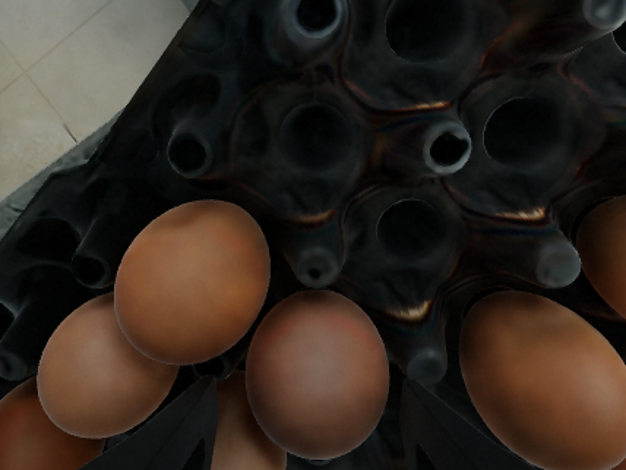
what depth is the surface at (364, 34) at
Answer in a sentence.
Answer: In camera coordinates, the surface at (364, 34) has a depth of 11.3 centimeters.
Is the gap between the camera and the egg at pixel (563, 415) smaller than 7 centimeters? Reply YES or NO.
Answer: NO.
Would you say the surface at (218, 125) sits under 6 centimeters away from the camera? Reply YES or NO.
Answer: NO.
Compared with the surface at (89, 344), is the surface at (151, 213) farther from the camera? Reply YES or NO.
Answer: YES.
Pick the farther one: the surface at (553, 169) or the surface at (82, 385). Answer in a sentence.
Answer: Of the surface at (553, 169) and the surface at (82, 385), the one sitting further away is the surface at (553, 169).
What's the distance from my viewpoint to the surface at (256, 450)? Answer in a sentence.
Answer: The range from the camera to the surface at (256, 450) is 12.0 centimeters.
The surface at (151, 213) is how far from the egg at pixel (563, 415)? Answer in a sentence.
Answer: The direct distance between the egg at pixel (563, 415) and the surface at (151, 213) works out to 12.4 centimeters.
